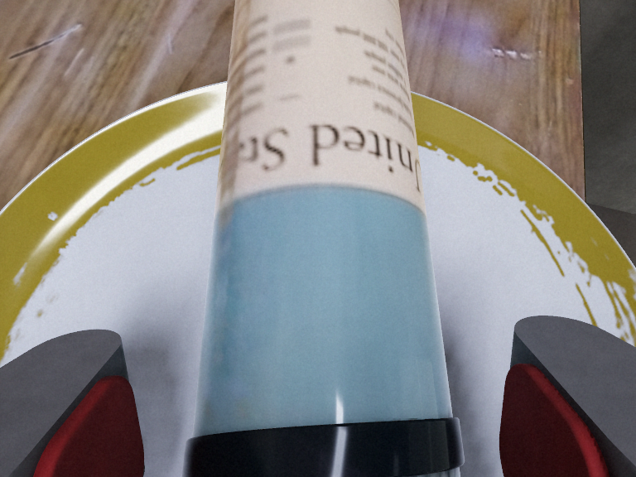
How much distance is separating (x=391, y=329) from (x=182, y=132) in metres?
0.136

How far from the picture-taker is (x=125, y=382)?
0.080m

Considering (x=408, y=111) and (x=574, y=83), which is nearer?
(x=408, y=111)

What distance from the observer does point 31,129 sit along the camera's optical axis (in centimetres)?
18.1

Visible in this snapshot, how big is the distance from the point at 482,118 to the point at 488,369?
0.120 metres

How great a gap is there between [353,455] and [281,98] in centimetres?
8.1

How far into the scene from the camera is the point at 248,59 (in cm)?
11.3

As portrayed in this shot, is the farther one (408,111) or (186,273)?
(186,273)

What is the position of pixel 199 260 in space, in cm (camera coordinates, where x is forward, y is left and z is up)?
(16.0, 4.8, -0.9)

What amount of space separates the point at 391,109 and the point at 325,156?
2.6 cm

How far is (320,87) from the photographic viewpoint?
0.326 ft

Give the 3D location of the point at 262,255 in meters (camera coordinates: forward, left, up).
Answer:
(0.086, 0.012, -0.004)

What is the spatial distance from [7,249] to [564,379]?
17.7 cm

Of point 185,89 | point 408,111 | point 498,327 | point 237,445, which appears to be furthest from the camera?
point 185,89

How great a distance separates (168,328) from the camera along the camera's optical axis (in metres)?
0.149

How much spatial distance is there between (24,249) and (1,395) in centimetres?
10.0

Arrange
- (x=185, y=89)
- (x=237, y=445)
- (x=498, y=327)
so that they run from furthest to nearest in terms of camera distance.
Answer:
(x=185, y=89) → (x=498, y=327) → (x=237, y=445)

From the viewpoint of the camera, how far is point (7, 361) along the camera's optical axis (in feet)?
0.455

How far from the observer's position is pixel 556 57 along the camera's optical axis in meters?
0.214

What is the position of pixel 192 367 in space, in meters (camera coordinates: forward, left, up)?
(0.144, 0.046, -0.047)

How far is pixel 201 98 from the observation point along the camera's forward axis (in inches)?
6.85

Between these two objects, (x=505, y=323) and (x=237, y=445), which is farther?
(x=505, y=323)

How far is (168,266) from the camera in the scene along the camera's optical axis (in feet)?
0.518
